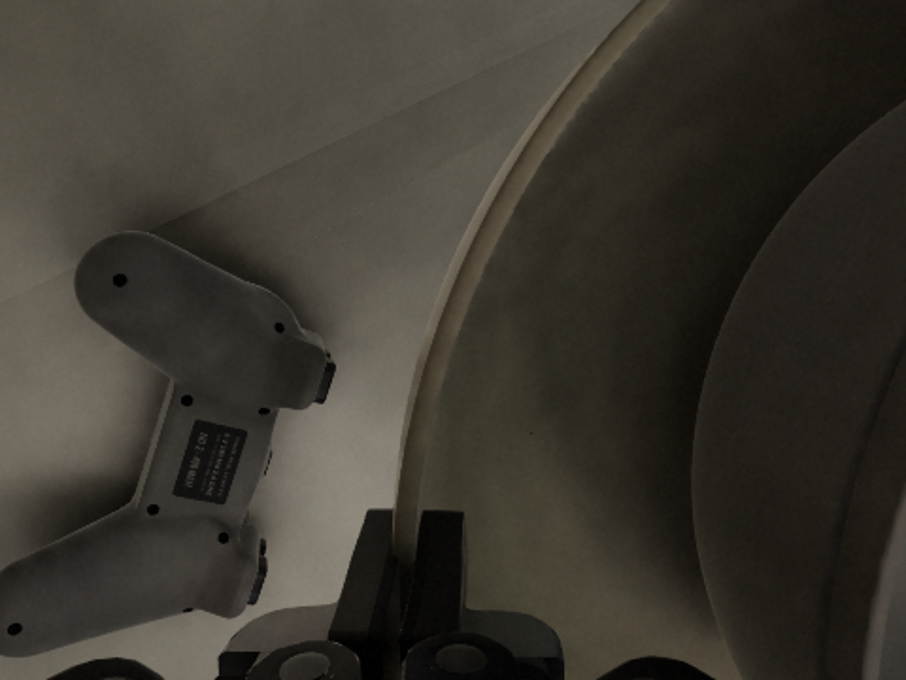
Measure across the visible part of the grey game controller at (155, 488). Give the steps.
Actual span ≈ 13.3 cm
Edges: (113, 632), (220, 268)
Apparent span = sqrt((220 - 113)^2 + (632 - 268)^2) = 379 px
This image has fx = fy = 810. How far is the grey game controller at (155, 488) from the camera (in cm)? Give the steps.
Distance from the camera = focal length * actual span / apparent span = 810 * 13.3 / 379 = 28.4 cm
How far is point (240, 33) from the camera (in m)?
0.292
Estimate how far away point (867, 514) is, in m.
0.098
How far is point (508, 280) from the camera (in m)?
0.151
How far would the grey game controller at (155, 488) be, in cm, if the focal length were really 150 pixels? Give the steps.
Distance from the camera = focal length * actual span / apparent span = 150 * 13.3 / 379 = 5.3 cm
